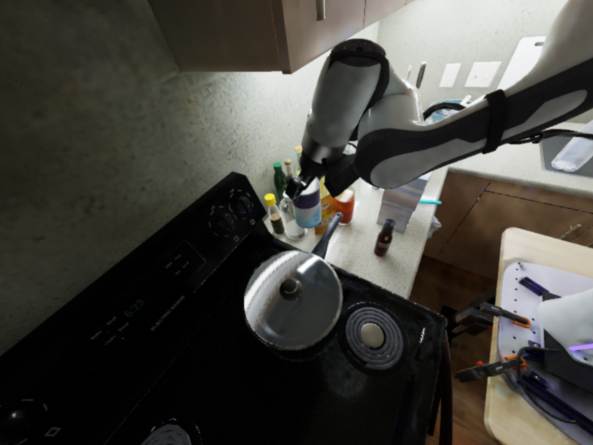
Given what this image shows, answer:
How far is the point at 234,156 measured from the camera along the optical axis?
26.13 inches

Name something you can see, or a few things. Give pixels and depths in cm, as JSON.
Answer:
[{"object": "glass pan lid", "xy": [288, 319], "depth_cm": 49.7}, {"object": "small dark sauce bottle", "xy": [382, 239], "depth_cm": 66.3}, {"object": "black cord", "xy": [519, 374], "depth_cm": 50.3}]

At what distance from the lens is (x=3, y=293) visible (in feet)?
1.119

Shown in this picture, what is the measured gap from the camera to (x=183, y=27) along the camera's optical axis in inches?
14.82

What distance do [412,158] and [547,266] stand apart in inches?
33.97

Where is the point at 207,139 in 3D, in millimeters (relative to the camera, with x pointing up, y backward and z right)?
(231, -564, -249)

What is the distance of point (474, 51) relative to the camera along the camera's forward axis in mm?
1132

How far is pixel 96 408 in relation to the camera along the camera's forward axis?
43.6 centimetres

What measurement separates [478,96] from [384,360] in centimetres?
158.1

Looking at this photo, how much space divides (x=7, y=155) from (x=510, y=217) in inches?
66.69

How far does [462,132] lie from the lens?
23.8cm

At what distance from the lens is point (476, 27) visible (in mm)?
1076

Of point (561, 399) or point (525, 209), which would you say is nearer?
point (561, 399)

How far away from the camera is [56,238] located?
0.375 metres

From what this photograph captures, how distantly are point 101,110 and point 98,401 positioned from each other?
0.608 m

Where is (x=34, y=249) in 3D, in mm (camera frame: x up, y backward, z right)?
(-48, -355, -468)

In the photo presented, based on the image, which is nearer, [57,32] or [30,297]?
[57,32]
